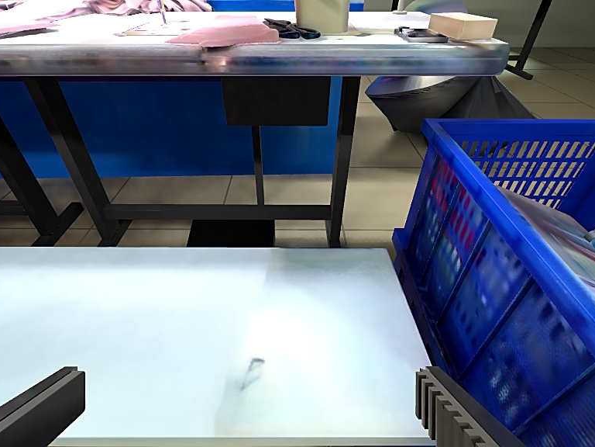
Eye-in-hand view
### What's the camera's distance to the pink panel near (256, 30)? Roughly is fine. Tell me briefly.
Depth: 60 cm.

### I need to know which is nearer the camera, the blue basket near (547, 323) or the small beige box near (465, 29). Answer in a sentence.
The blue basket is nearer.

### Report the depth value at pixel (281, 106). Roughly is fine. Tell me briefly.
84 cm or so.

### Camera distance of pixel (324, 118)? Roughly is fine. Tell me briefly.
Depth: 86 cm.

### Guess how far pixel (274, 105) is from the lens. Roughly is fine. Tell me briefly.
About 84 cm from the camera.

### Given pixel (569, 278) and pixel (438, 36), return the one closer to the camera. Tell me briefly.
Should be pixel (569, 278).

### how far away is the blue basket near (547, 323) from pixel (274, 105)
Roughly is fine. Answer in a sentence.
It comes to 72 cm.

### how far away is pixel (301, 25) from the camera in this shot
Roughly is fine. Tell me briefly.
Maybe 63 cm.

